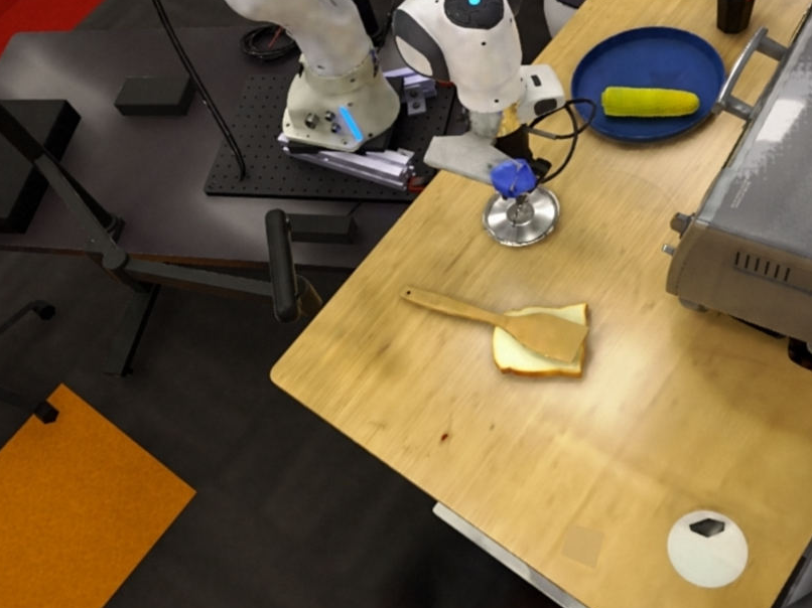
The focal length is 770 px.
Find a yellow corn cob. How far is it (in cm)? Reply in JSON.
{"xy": [652, 104], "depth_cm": 121.2}
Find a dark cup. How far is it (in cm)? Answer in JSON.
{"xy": [732, 6], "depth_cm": 123.7}
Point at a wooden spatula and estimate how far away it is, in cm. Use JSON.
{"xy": [558, 339], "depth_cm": 106.6}
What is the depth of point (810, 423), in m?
0.98
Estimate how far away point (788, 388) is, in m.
1.00
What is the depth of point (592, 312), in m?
1.11
